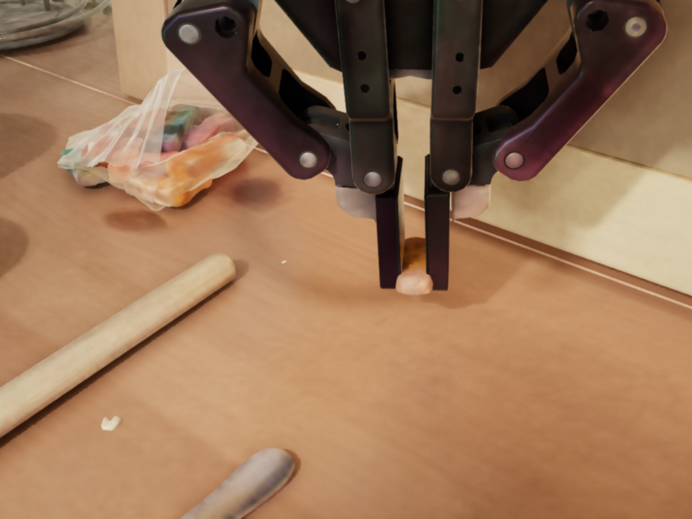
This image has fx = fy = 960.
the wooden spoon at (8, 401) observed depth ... 27.5 centimeters.
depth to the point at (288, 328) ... 32.2 centimeters.
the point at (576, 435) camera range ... 27.0 centimeters.
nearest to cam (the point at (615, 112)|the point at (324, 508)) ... The point at (324, 508).
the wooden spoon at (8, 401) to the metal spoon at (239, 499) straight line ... 7.6 centimeters.
